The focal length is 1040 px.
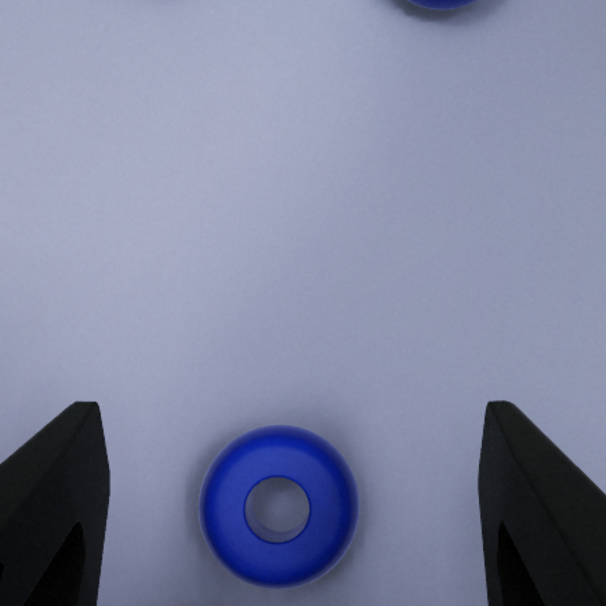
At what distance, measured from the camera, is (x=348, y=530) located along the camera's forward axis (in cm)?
17.6

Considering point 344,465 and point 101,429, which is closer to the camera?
point 101,429

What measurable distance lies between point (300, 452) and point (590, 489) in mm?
82

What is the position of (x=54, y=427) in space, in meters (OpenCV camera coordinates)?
(-0.028, 0.014, 0.117)

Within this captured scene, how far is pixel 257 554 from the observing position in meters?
0.174

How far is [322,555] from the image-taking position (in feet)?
0.571

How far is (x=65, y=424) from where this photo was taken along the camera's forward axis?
117mm

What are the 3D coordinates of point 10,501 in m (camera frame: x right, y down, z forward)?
(-0.027, 0.019, 0.098)

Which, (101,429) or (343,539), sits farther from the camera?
(343,539)

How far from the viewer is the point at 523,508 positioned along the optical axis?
10.4 cm

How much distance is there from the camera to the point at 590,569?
0.277 feet

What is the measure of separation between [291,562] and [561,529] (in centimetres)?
8.9

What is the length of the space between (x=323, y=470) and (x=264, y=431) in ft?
0.042

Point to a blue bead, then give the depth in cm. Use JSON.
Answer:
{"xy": [236, 481], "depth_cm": 17.6}

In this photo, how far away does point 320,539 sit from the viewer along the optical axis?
0.571 ft

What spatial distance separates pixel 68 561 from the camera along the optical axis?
0.118 meters

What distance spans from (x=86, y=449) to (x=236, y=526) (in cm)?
6.0
